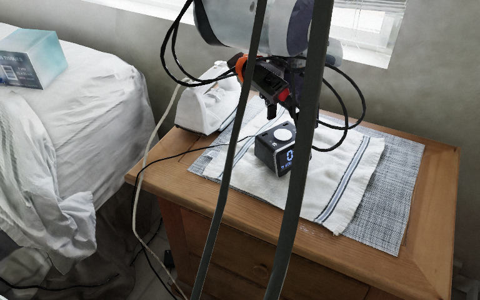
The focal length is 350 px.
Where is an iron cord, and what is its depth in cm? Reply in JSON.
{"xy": [138, 190], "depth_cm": 75.5}
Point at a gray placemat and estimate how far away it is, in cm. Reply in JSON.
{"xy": [387, 204], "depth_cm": 70.0}
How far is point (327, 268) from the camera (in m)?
0.70
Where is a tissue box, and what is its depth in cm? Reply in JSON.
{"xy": [24, 48], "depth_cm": 89.0}
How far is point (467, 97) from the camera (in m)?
0.82
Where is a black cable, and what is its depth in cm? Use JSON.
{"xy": [34, 287], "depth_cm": 80.8}
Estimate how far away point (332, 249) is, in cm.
62.6
